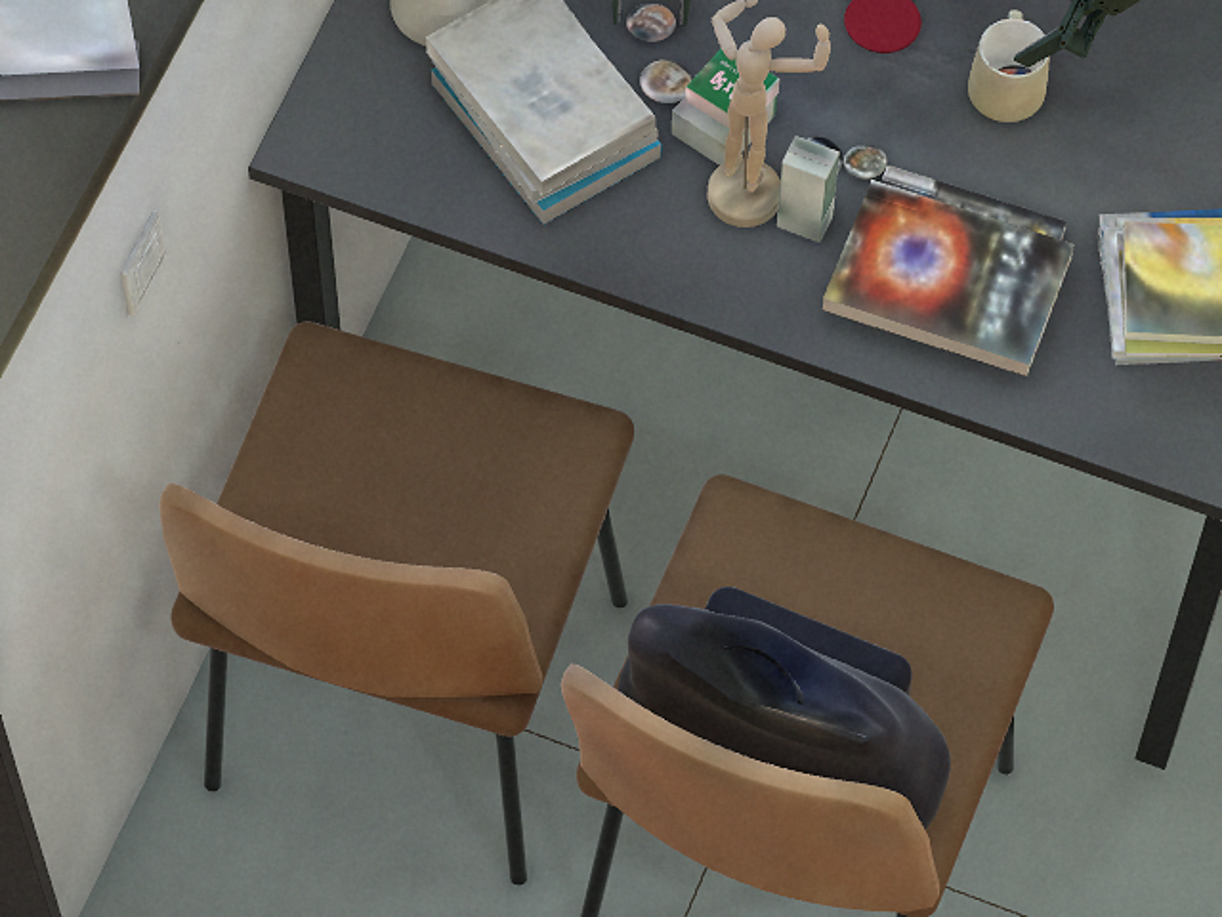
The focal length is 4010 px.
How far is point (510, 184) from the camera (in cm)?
451.2
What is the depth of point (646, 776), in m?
4.185
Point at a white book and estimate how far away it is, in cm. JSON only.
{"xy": [522, 92], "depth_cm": 447.2}
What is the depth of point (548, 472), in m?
4.633
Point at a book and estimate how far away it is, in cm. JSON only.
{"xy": [944, 285], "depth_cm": 439.0}
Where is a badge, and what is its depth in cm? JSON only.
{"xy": [646, 21], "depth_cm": 461.0}
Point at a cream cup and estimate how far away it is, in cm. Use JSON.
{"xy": [993, 46], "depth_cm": 456.2}
